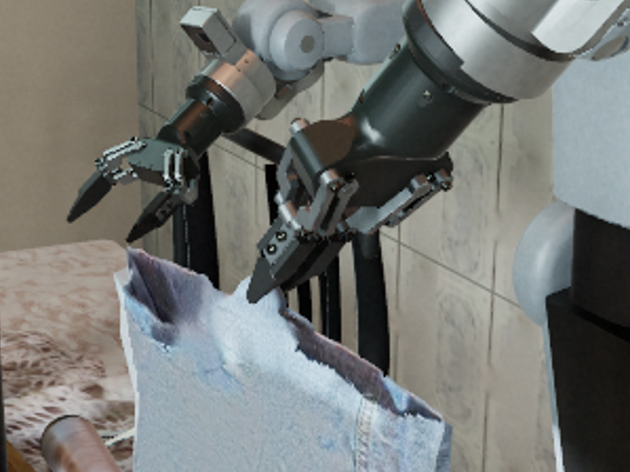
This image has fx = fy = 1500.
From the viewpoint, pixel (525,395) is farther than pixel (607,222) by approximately 1.04 m.
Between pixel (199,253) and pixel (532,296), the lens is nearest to pixel (532,296).
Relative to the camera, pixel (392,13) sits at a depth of 1.62 m.
